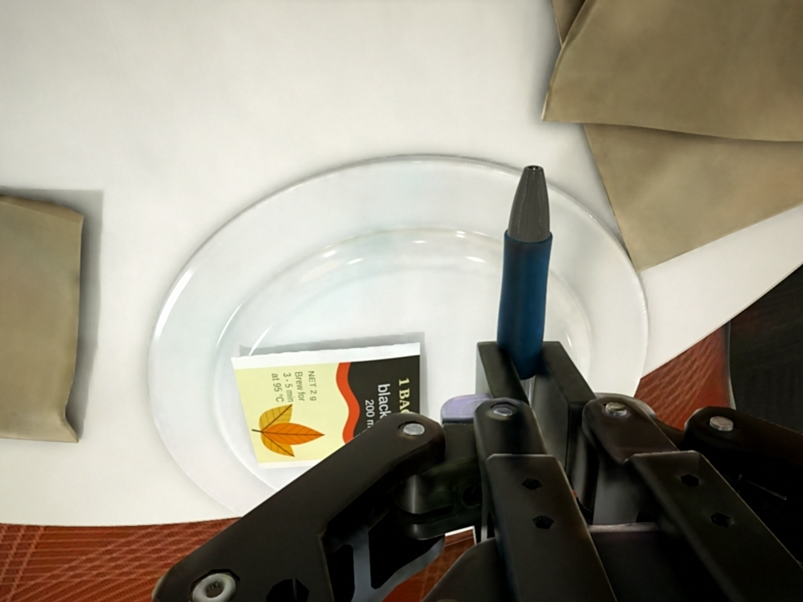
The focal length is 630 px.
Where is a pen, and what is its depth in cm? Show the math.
Pixel: (526, 263)
Opposite edges: (501, 283), (546, 287)
Size in the image = √((546 - 501)² + (287 - 283)²) = 45 px
Real size ≈ 1.1 cm
Depth = focal length × real size / size in the image = 630 × 1.1 / 45 = 15.4 cm
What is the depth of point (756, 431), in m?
0.116
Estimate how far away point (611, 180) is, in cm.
20.2
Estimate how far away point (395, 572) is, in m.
0.115
